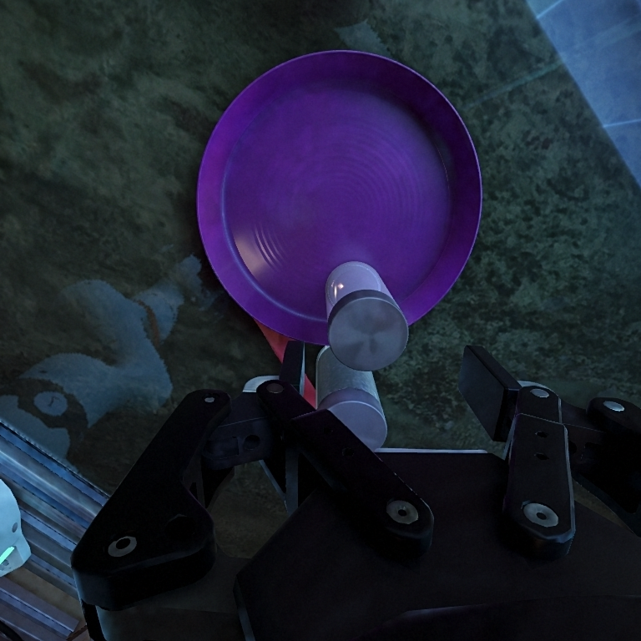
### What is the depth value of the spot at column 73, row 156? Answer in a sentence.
It's 10.3in away.

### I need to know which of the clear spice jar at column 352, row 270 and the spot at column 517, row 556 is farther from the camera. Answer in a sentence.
That's the clear spice jar at column 352, row 270.

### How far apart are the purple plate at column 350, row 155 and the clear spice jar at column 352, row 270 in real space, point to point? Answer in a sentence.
They're about 3.0in apart.

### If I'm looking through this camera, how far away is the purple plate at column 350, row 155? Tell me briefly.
About 10.2in from the camera.

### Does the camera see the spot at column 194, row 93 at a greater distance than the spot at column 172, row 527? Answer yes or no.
yes

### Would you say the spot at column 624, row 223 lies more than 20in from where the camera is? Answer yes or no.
no

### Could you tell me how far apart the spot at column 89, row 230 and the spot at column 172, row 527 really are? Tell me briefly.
10.5in or so.

